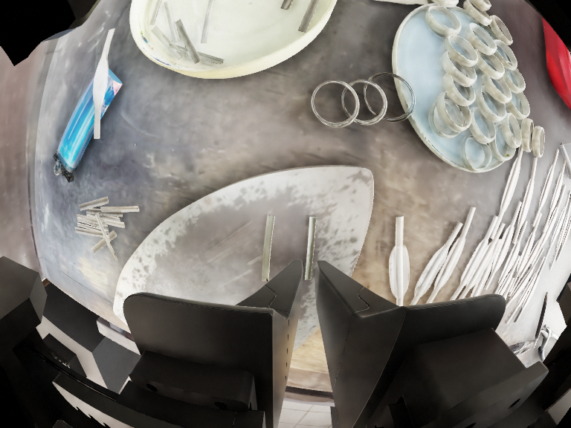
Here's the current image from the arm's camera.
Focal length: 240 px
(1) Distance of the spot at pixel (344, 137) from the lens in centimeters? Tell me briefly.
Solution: Close to 10.5 cm.
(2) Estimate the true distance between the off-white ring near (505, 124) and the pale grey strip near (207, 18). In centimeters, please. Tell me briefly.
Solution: Estimated: 17.0 cm.
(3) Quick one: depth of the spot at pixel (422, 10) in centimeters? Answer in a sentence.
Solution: It's roughly 7.9 cm from the lens.
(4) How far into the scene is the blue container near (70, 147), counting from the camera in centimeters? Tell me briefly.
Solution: 10.0 cm or so.
